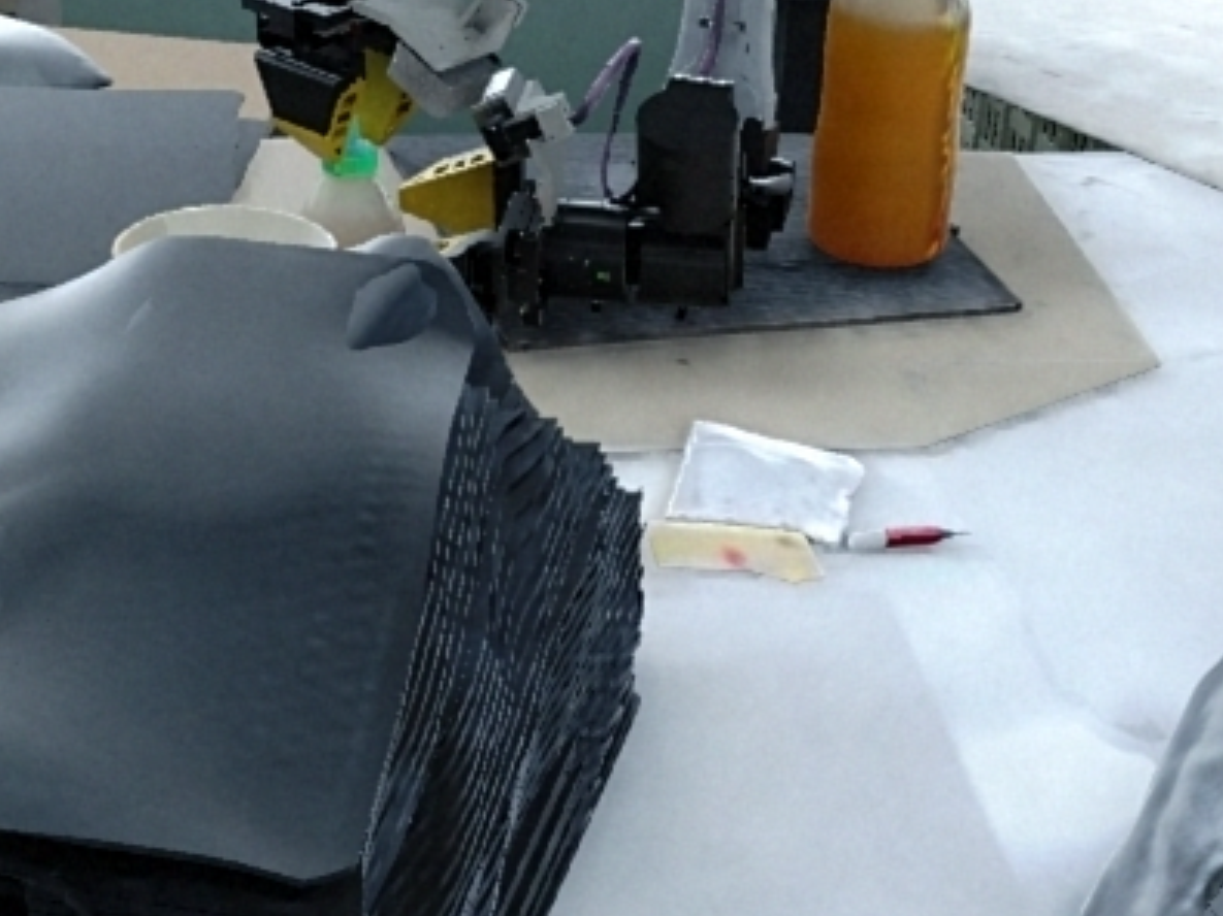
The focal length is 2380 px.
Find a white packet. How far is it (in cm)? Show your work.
Position in the image: (716, 515)
Opposite edges: (674, 492), (842, 535)
Size in pixels = √((842 − 674)² + (535 − 492)²) = 173 px
Physical size ≈ 9.1 cm
Depth = focal length × physical size / size in pixels = 2380 × 9.1 / 173 = 125.2 cm
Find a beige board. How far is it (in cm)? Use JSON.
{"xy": [930, 391], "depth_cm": 134.8}
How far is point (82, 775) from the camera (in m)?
0.687
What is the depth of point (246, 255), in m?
0.985
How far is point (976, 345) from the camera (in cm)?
140.5
